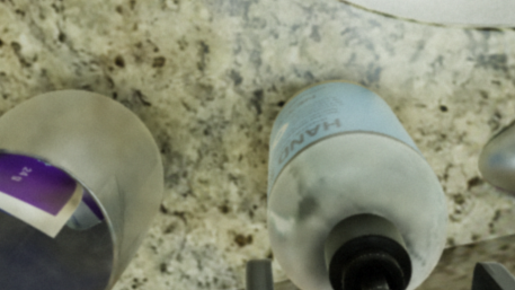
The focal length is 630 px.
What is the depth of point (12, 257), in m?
0.30
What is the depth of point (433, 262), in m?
0.22
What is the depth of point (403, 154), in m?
0.22
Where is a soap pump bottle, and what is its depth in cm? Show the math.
Location: (356, 172)
Opposite edges: (271, 248), (417, 148)
Size in the image = sqrt((417 - 271)^2 + (248 - 148)^2) = 177 px
Real size ≈ 6.4 cm
Depth = focal length * real size / size in the image = 630 * 6.4 / 177 = 22.8 cm
